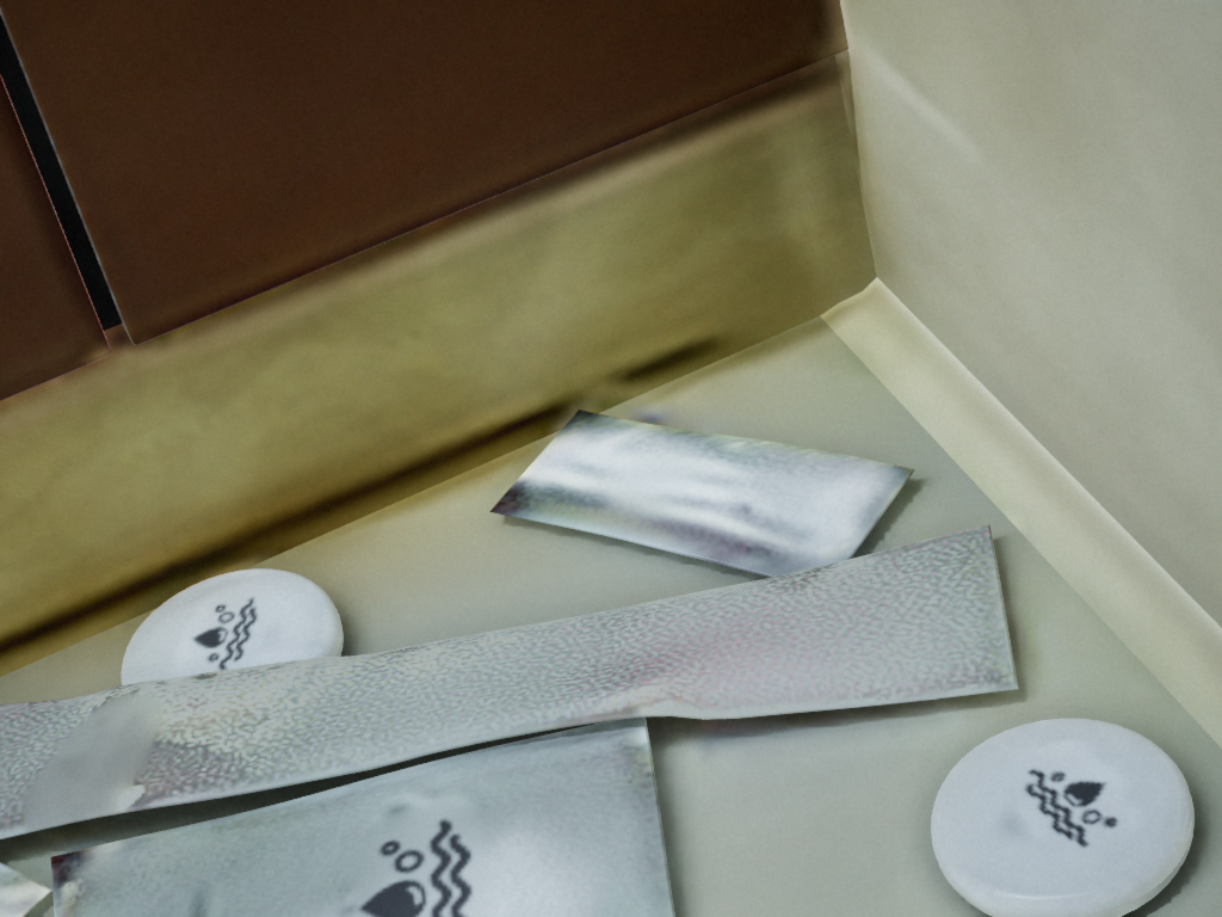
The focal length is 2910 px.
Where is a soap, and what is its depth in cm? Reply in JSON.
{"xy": [1059, 811], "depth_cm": 47.7}
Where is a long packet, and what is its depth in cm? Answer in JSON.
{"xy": [696, 641], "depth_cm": 52.3}
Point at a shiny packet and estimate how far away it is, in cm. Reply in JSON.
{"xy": [721, 523], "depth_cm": 55.4}
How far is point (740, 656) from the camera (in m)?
0.519
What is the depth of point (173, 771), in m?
0.525
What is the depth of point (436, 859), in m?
0.497
